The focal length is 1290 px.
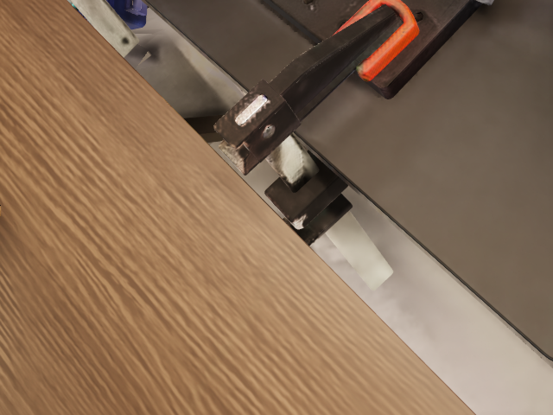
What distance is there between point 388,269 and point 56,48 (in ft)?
0.782

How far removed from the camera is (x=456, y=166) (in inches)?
23.14

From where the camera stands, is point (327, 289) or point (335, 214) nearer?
point (327, 289)

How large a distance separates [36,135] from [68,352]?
128 mm

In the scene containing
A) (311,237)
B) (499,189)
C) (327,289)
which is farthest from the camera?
(311,237)

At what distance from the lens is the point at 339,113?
24.27 inches

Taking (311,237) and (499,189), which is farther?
(311,237)

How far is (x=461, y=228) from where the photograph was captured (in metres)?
0.576

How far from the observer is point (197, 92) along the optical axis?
1.394 meters

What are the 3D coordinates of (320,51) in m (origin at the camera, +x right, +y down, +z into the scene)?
(0.020, -0.071, 0.584)

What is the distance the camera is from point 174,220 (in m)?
0.662

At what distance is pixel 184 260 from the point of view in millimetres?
652

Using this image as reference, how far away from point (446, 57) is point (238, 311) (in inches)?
6.25

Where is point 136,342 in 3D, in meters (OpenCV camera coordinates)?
(-0.070, 0.067, 0.644)

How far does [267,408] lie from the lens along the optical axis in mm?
611

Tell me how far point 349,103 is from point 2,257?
0.684 feet

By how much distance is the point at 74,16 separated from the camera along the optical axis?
72.8 centimetres
